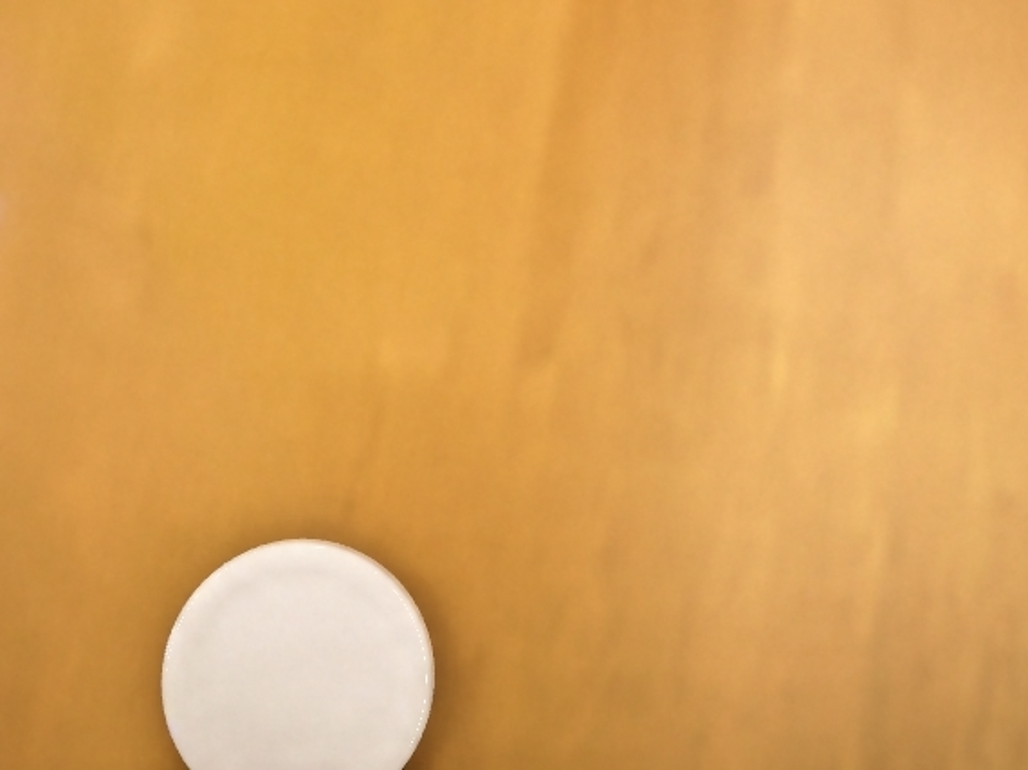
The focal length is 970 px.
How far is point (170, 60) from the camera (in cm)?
11.6
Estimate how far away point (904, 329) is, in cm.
11.3
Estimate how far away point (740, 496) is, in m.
0.111
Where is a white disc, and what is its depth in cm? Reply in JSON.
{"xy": [329, 682], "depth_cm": 10.5}
